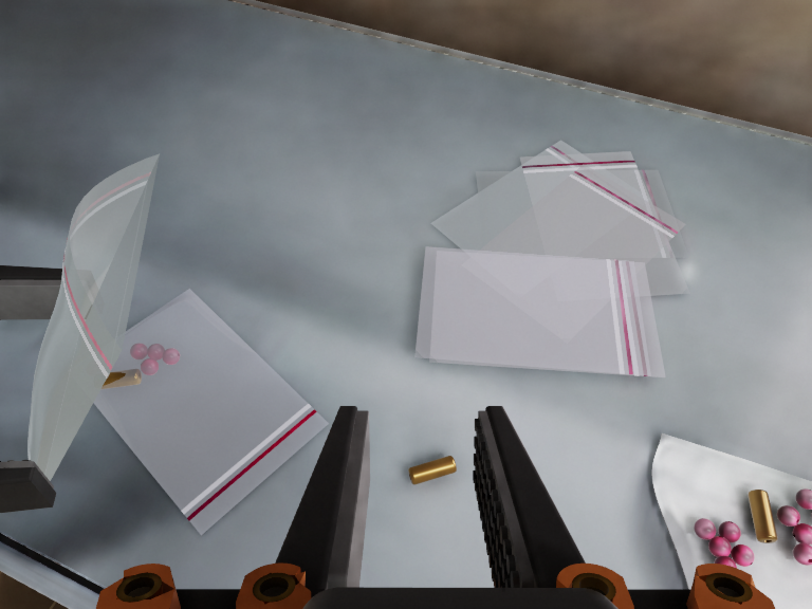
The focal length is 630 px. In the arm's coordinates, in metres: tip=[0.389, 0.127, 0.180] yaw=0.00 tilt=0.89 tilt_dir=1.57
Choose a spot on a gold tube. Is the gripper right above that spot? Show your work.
Gold tube: pixel (427, 472)
Spot straight below the gripper: (417, 558)
Error right in the picture ≈ 0.005 m
Error up in the picture ≈ 0.032 m
Picture right, in the arm's axes = (cos(yaw), sin(yaw)) = (cos(0.00), sin(0.00)) = (1.000, 0.000)
Picture up, in the arm's axes = (-sin(yaw), cos(yaw)) = (0.000, 1.000)
Move = error right * picture right + error up * picture up = 0.005 * (1.000, 0.000) + 0.032 * (0.000, 1.000) = (0.005, 0.032) m
Goal = tip + move = (0.389, 0.127) + (0.005, 0.032) = (0.394, 0.159) m
Length of the move = sqrt(0.005^2 + 0.032^2) = 0.032 m
Lined up (within 0.02 m)? 0.032 >= 0.02, so no
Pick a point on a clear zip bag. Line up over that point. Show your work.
Clear zip bag: pixel (62, 402)
Spot straight below the gripper: (417, 558)
Error right in the picture ≈ -0.100 m
Error up in the picture ≈ 0.017 m
Picture right, in the arm's axes = (cos(yaw), sin(yaw)) = (cos(0.00), sin(0.00)) = (1.000, 0.000)
Picture up, in the arm's axes = (-sin(yaw), cos(yaw)) = (0.000, 1.000)
Move = error right * picture right + error up * picture up = -0.100 * (1.000, 0.000) + 0.017 * (0.000, 1.000) = (-0.100, 0.017) m
Goal = tip + move = (0.389, 0.127) + (-0.100, 0.017) = (0.289, 0.144) m
Length of the move = sqrt((-0.100)^2 + 0.017^2) = 0.101 m
Lined up to begin with (within 0.02 m)? 0.101 >= 0.02, so no
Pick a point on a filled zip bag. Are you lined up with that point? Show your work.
Filled zip bag: pixel (183, 352)
Spot straight below the gripper: (417, 558)
Error right in the picture ≈ -0.107 m
Error up in the picture ≈ 0.089 m
Picture right, in the arm's axes = (cos(yaw), sin(yaw)) = (cos(0.00), sin(0.00)) = (1.000, 0.000)
Picture up, in the arm's axes = (-sin(yaw), cos(yaw)) = (0.000, 1.000)
Move = error right * picture right + error up * picture up = -0.107 * (1.000, 0.000) + 0.089 * (0.000, 1.000) = (-0.107, 0.089) m
Goal = tip + move = (0.389, 0.127) + (-0.107, 0.089) = (0.282, 0.216) m
Length of the move = sqrt((-0.107)^2 + 0.089^2) = 0.139 m
Lined up (within 0.02 m)? 0.139 >= 0.02, so no
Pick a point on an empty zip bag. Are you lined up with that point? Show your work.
Empty zip bag: pixel (461, 316)
Spot straight below the gripper: (417, 558)
Error right in the picture ≈ 0.023 m
Error up in the picture ≈ 0.110 m
Picture right, in the arm's axes = (cos(yaw), sin(yaw)) = (cos(0.00), sin(0.00)) = (1.000, 0.000)
Picture up, in the arm's axes = (-sin(yaw), cos(yaw)) = (0.000, 1.000)
Move = error right * picture right + error up * picture up = 0.023 * (1.000, 0.000) + 0.110 * (0.000, 1.000) = (0.023, 0.110) m
Goal = tip + move = (0.389, 0.127) + (0.023, 0.110) = (0.412, 0.237) m
Length of the move = sqrt(0.023^2 + 0.110^2) = 0.112 m
Lined up (within 0.02 m)? 0.112 >= 0.02, so no
